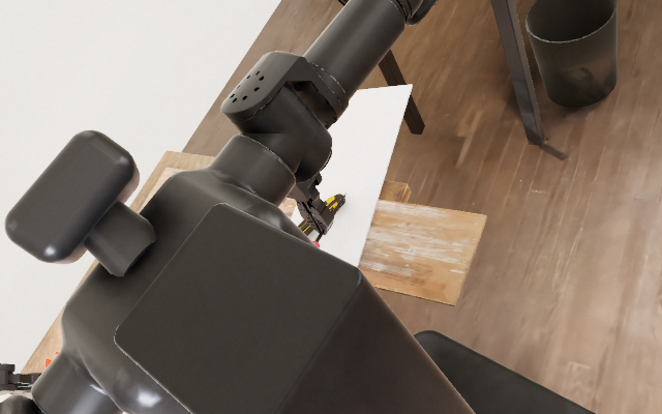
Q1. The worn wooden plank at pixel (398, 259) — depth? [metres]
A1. Approx. 1.17 metres.

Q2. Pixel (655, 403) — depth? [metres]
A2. Approx. 1.49 metres.

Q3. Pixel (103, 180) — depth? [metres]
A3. Approx. 0.64 metres.

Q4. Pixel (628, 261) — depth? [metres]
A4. Approx. 1.72 metres.

